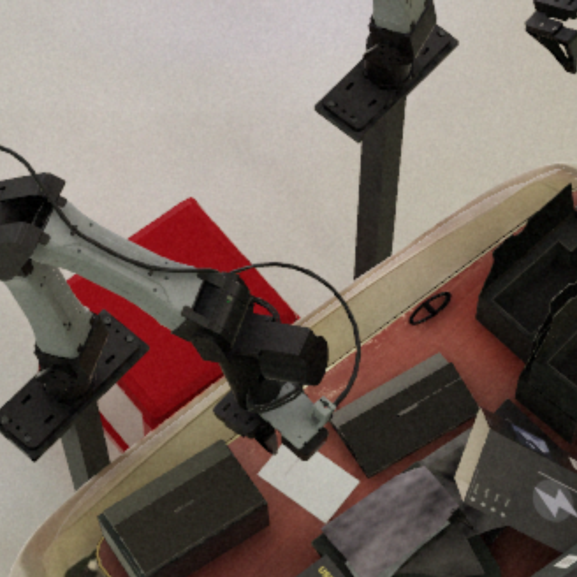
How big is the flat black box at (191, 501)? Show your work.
True size: about 16.8 cm
Endpoints: (125, 543), (243, 469)
Size in the image = sqrt((243 - 125)^2 + (543 - 469)^2) = 139 px
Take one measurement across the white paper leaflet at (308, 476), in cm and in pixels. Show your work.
True size: about 6.8 cm
Endpoints: (292, 499), (323, 456)
Size in the image = sqrt((323 - 292)^2 + (499 - 456)^2) = 53 px
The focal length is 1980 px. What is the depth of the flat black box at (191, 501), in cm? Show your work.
Depth = focal length * true size / size in the image = 1980 * 16.8 / 139 = 239.3 cm
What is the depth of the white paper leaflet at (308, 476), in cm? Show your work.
Depth = focal length * true size / size in the image = 1980 * 6.8 / 53 = 254.0 cm
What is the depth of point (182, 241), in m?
3.01
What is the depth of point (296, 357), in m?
2.17
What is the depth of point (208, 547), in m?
2.39
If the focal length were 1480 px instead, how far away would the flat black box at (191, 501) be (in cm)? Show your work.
Depth = focal length * true size / size in the image = 1480 * 16.8 / 139 = 178.9 cm
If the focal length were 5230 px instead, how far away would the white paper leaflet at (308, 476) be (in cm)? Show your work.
Depth = focal length * true size / size in the image = 5230 * 6.8 / 53 = 671.0 cm
